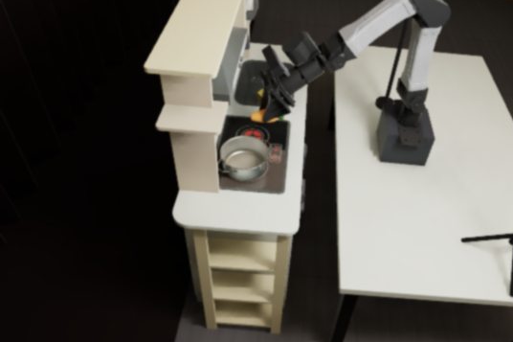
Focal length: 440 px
**Question:** how wide the silver pot is?
[A] 4.7 inches
[B] 7.8 inches
**Answer:** [A]

**Question:** Please tell me the depth of the silver pot as seen from the camera.
[A] 10.5 inches
[B] 22.0 inches
[C] 45.8 inches
**Answer:** [C]

